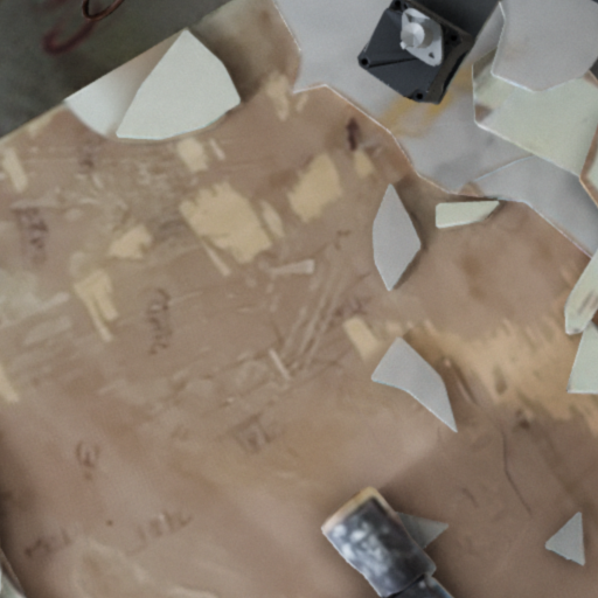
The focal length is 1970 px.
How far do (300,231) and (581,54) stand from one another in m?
0.124

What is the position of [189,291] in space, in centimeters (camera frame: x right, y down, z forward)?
(-4.1, -0.3, 73.6)

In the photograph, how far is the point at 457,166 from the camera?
2.417ft

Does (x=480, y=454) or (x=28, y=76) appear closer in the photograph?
(x=480, y=454)

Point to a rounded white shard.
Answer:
[186,78]

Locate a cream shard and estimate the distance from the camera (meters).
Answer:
[572,124], 0.734 meters

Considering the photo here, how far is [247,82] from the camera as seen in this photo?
757 millimetres

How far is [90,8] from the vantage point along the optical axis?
1.058 m

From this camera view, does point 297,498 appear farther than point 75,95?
No

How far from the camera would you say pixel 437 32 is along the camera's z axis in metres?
0.608

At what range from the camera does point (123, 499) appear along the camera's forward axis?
0.717 m

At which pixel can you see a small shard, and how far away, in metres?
(480,208), 0.731 metres

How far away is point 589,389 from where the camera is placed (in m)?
0.708

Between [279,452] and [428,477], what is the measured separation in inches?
2.15

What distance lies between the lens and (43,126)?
2.494ft

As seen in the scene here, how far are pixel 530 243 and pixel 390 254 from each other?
0.052m

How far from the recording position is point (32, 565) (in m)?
0.714

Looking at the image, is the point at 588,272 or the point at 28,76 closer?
the point at 588,272

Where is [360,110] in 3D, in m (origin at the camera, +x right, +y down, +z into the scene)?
(0.023, -0.072, 0.748)

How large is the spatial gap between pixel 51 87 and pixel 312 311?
0.366 meters
